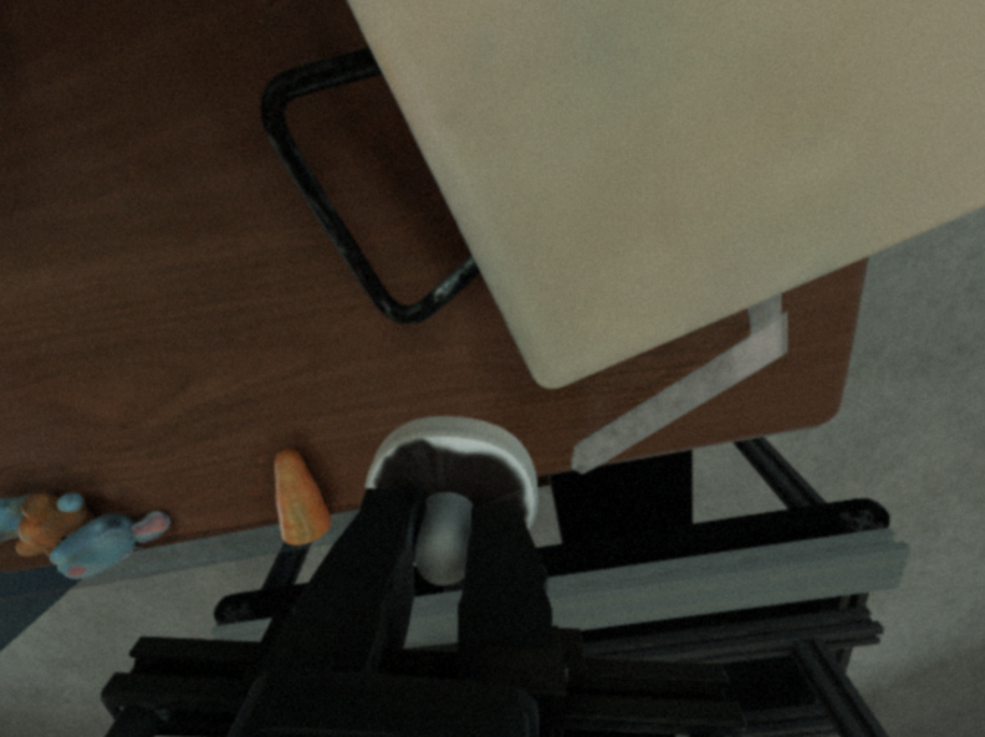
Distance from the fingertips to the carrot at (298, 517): 0.202 meters.
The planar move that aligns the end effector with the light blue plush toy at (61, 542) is 0.251 meters to the left and 0.133 meters down.
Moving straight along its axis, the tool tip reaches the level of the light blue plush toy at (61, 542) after 0.125 meters.
